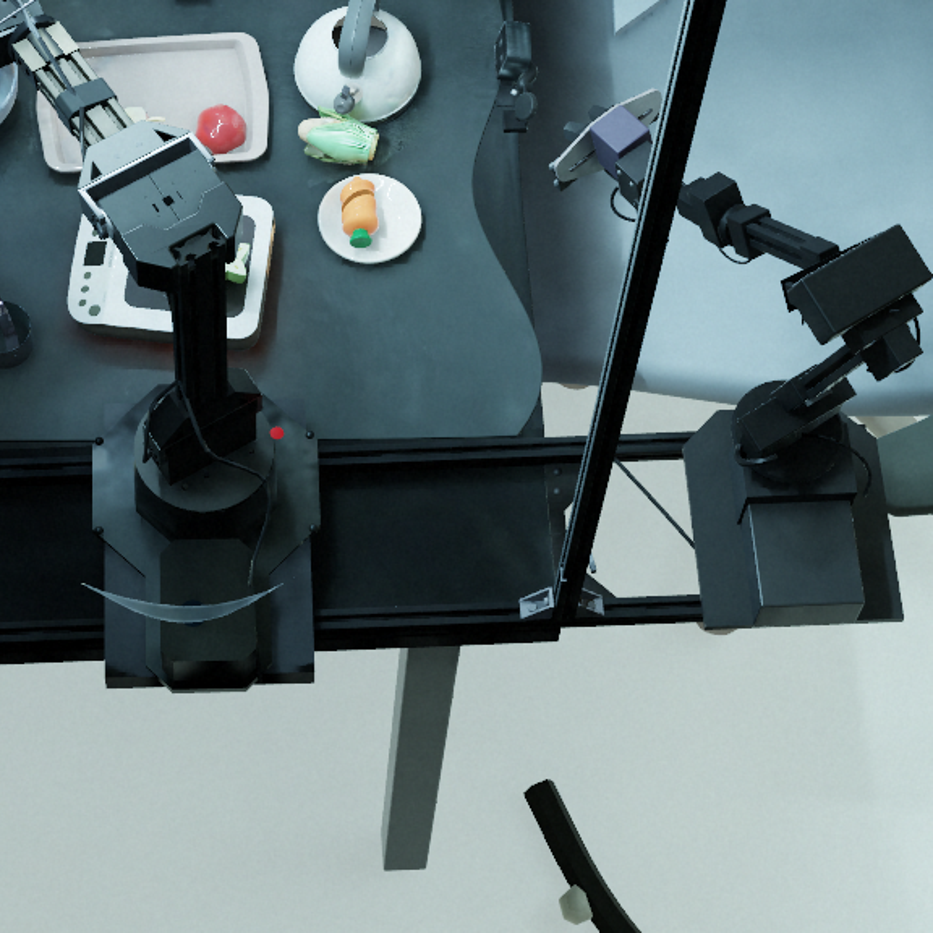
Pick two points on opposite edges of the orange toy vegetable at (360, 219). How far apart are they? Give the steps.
Actual size ≈ 4.9 cm
Edges: (360, 196), (360, 247)
Apparent size = 247 − 196 = 51 px
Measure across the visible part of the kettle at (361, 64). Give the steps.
Actual size ≈ 12.1 cm
Edges: (312, 110), (403, 25)
Apparent size = √((403 − 312)² + (110 − 25)²) = 125 px
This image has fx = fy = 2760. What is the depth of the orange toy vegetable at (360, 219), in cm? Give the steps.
Depth = focal length × actual size / apparent size = 2760 × 4.9 / 51 = 265.2 cm
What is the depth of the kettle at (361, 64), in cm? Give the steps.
Depth = focal length × actual size / apparent size = 2760 × 12.1 / 125 = 267.2 cm
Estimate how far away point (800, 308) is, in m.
2.180
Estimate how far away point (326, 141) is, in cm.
265.2
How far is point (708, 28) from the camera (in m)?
1.652
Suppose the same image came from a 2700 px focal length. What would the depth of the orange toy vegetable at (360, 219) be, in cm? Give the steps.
Depth = focal length × actual size / apparent size = 2700 × 4.9 / 51 = 259.4 cm
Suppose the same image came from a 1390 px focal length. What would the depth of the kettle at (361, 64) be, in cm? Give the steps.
Depth = focal length × actual size / apparent size = 1390 × 12.1 / 125 = 134.6 cm
